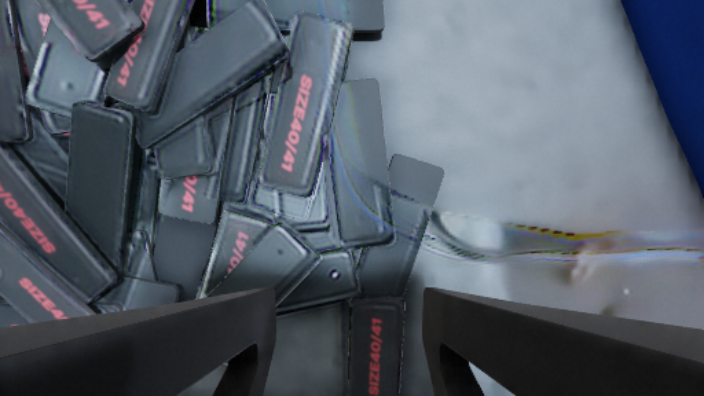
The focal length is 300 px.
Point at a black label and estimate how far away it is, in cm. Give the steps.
Position in the image: (369, 362)
Edge pixels: (349, 345), (402, 347)
Span in the image = √((402 - 349)² + (347 - 345)²) = 53 px
Physical span ≈ 2.3 cm
Distance from the camera = focal length × physical span / span in the image = 300 × 2.3 / 53 = 13.0 cm
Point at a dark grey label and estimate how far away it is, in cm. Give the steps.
Position in the image: (186, 151)
Edge pixels: (179, 129), (186, 175)
Span in the image = √((186 - 179)² + (175 - 129)²) = 47 px
Physical span ≈ 1.8 cm
Distance from the camera = focal length × physical span / span in the image = 300 × 1.8 / 47 = 11.5 cm
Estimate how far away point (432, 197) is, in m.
0.126
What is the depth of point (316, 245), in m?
0.130
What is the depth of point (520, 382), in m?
0.034
